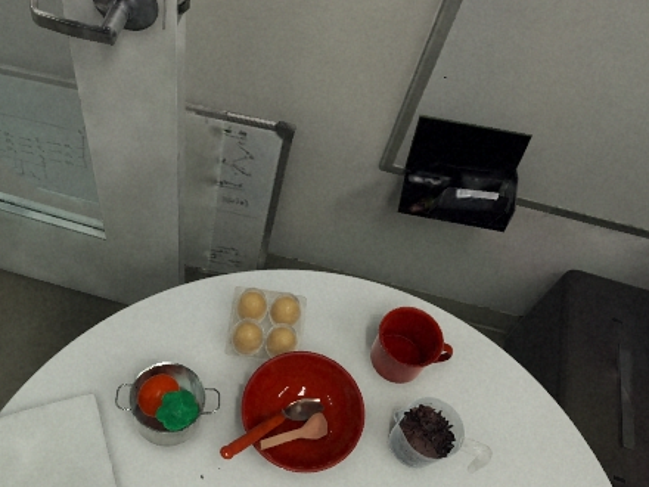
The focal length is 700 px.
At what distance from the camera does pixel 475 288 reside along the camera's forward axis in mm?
1743

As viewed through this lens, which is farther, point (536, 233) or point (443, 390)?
point (536, 233)

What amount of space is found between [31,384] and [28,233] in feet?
2.377

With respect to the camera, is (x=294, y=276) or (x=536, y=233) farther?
(x=536, y=233)

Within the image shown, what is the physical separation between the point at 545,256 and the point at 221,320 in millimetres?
867

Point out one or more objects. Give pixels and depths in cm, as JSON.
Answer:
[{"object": "steel pot", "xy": [154, 436], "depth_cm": 85.5}, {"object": "clear measuring cup", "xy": [415, 461], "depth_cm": 89.2}, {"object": "red mug", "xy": [394, 362], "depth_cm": 93.7}]

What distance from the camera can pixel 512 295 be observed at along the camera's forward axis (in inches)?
68.49

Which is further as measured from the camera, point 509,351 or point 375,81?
point 509,351

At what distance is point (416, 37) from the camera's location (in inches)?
45.24

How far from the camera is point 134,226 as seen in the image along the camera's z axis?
140.8 cm

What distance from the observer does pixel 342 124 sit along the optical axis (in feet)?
4.418

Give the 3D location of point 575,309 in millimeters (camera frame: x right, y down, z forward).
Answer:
(534, 141, 1512)

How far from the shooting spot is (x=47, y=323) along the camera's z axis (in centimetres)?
167.1

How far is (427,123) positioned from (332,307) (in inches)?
16.99

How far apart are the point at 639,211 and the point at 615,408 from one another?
38.6 cm

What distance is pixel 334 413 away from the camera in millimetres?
942

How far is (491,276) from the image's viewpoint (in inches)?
66.38

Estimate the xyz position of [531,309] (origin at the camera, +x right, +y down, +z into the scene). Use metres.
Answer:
(0.501, 0.160, 1.714)
